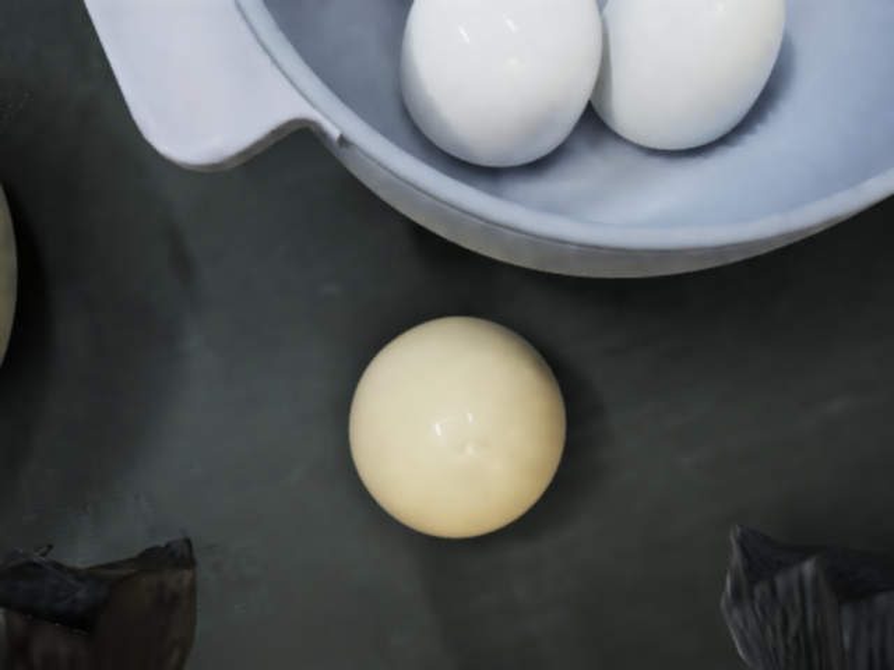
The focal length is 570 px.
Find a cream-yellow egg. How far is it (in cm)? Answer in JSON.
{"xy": [453, 427], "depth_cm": 8.4}
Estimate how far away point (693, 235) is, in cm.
6.8
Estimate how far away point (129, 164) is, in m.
0.124
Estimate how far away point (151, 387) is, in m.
0.119
